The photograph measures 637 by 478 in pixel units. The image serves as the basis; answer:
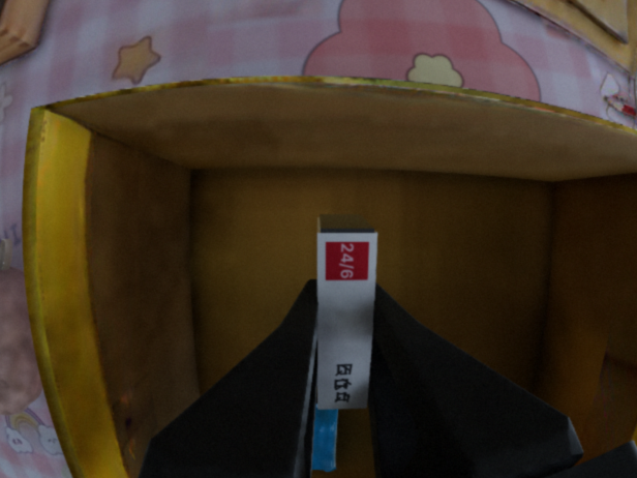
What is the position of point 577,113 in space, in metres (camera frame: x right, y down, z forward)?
(0.065, -0.031, 0.064)

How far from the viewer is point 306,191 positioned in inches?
6.91

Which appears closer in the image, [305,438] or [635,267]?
[305,438]

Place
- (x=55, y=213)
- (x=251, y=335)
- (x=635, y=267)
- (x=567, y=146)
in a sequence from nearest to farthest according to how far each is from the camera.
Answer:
1. (x=55, y=213)
2. (x=567, y=146)
3. (x=635, y=267)
4. (x=251, y=335)

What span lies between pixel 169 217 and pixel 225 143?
0.180 ft

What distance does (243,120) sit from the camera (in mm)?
88

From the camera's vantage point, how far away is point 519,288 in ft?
0.59

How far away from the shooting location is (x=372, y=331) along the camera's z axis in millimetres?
87

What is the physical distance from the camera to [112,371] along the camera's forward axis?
0.311 ft

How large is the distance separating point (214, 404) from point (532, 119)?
0.305 feet

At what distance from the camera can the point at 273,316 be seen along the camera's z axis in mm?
179

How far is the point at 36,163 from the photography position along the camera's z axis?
62 mm

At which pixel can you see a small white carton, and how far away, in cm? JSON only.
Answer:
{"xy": [353, 302], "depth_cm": 8.5}

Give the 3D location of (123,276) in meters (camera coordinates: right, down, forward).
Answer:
(-0.069, 0.014, 0.107)

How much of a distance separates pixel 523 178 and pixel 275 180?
0.14m

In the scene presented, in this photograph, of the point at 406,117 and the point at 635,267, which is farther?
the point at 635,267

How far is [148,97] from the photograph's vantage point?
6.6 centimetres

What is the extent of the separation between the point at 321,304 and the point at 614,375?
16.1cm
